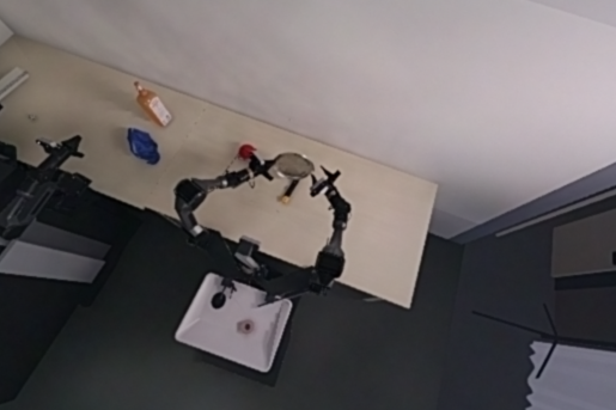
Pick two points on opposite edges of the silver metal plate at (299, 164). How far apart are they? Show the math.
Real size ~ 19.7 cm
Opposite edges: (273, 166), (311, 166)
Size in pixels = 311 - 273 = 38 px
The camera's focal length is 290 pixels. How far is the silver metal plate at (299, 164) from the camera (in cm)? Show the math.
Distance from the camera = focal length * real size / size in pixels = 290 * 19.7 / 38 = 150.3 cm
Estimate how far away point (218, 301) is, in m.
1.359
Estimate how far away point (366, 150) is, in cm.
159.1
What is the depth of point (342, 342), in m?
1.990
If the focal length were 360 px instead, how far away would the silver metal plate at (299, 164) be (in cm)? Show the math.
Distance from the camera = focal length * real size / size in pixels = 360 * 19.7 / 38 = 186.6 cm
